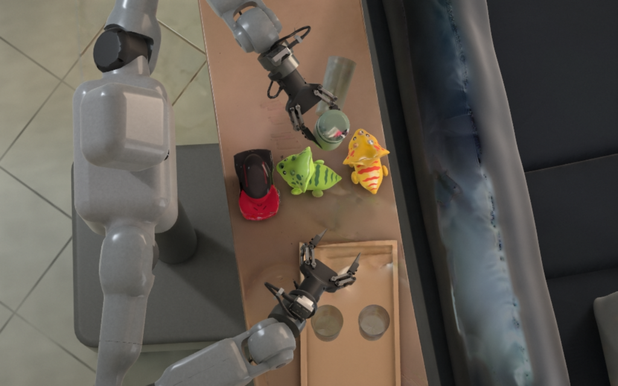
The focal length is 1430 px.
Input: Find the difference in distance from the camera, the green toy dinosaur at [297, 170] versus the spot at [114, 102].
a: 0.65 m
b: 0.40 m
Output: a
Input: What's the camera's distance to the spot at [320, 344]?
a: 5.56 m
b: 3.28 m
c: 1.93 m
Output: b
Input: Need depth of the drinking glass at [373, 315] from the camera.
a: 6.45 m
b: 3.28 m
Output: b
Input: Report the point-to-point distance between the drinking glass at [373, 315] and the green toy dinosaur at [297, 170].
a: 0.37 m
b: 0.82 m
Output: a
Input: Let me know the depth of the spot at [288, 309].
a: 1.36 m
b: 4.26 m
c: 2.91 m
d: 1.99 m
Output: c
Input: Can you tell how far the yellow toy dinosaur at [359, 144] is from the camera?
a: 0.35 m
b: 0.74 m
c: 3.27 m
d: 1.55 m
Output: c
